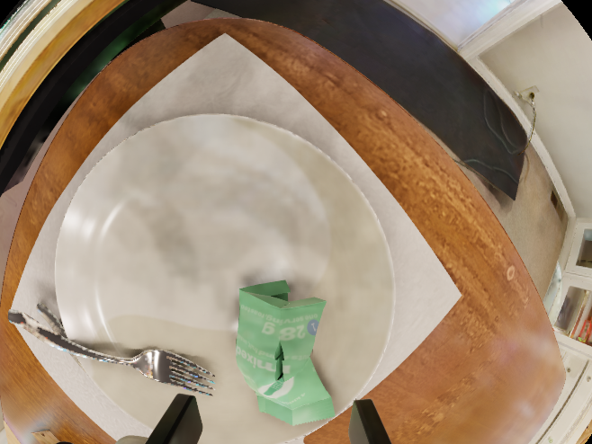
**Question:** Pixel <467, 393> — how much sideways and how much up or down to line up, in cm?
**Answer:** right by 20.1 / down by 10.7

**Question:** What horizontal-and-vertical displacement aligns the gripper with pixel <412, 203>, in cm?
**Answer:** right by 9.4 / up by 9.0

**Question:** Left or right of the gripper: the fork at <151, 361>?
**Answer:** left

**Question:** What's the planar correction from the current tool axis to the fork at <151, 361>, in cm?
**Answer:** left by 8.8 / down by 1.8

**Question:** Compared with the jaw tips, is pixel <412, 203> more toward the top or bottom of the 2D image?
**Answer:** top

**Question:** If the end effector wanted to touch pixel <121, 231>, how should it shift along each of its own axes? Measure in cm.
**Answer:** left by 10.0 / up by 7.1 / forward by 5.2

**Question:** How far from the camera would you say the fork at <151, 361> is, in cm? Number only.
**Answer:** 13.6

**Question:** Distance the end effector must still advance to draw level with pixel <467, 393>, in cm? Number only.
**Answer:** 9.3

